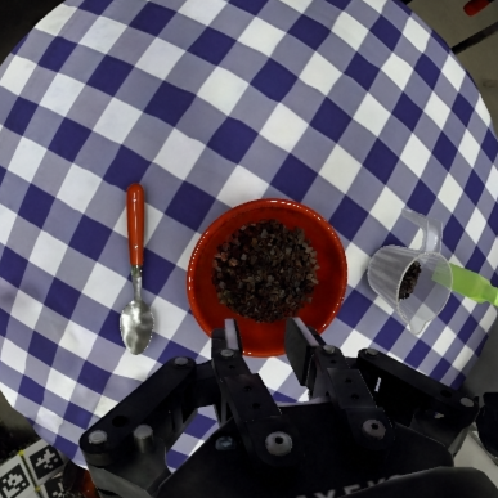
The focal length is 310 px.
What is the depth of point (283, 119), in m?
0.300
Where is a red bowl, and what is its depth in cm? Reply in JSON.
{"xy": [267, 339], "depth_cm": 33.1}
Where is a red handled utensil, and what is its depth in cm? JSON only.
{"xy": [140, 322], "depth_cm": 35.3}
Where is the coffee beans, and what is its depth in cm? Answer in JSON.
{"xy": [225, 273], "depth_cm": 33.3}
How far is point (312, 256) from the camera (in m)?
0.323
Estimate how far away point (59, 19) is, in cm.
24.9
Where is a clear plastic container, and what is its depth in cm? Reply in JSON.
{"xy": [385, 279], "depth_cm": 29.8}
